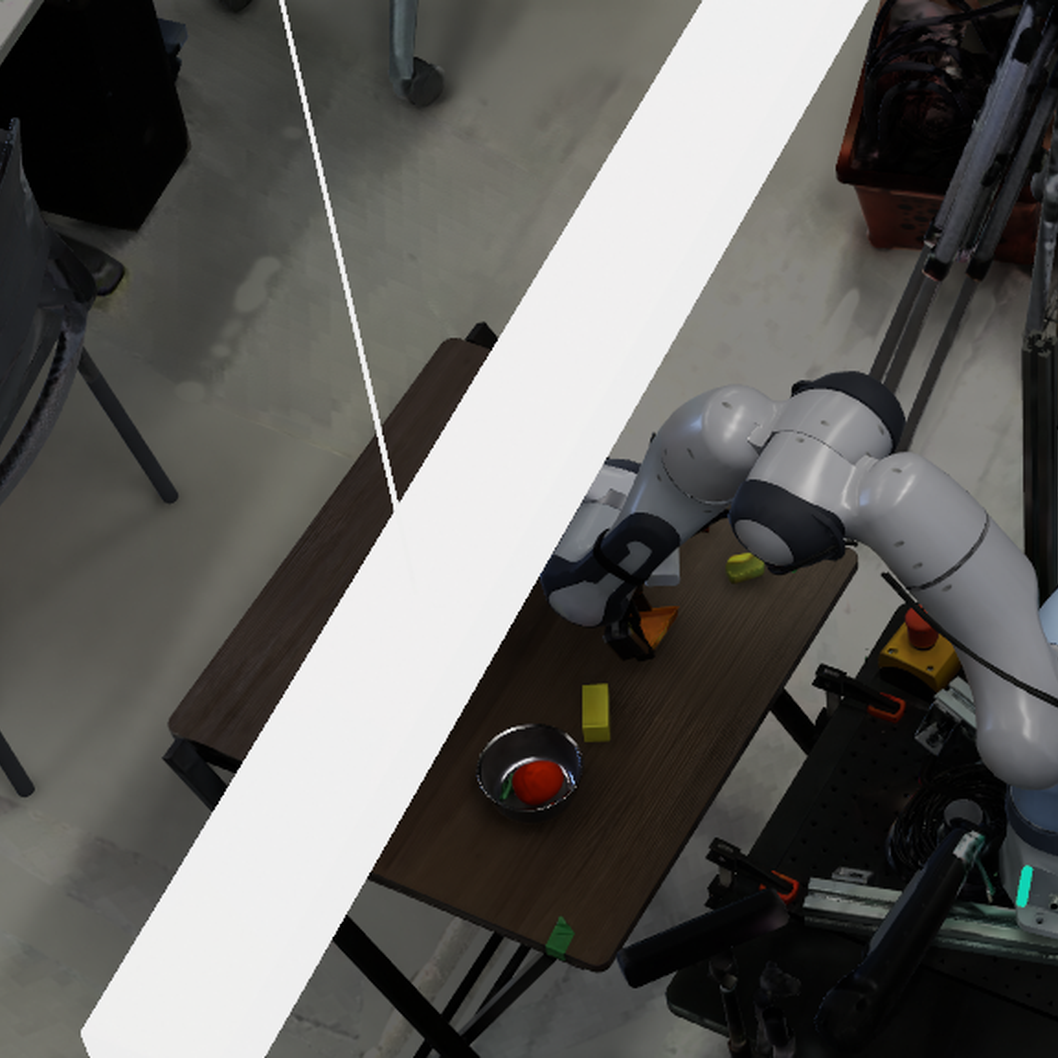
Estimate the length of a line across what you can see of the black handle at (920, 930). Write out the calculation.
Actual size ≈ 31.1 cm
Opposite edges: (835, 1050), (1001, 817)
Apparent size = sqrt((1001 - 835)^2 + (1050 - 817)^2) = 286 px
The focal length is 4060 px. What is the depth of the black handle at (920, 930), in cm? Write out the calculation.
Depth = focal length * actual size / apparent size = 4060 * 31.1 / 286 = 441.5 cm
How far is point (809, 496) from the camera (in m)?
3.974
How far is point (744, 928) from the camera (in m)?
4.054
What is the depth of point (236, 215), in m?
6.102
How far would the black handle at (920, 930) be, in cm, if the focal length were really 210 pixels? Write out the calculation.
Depth = focal length * actual size / apparent size = 210 * 31.1 / 286 = 22.8 cm
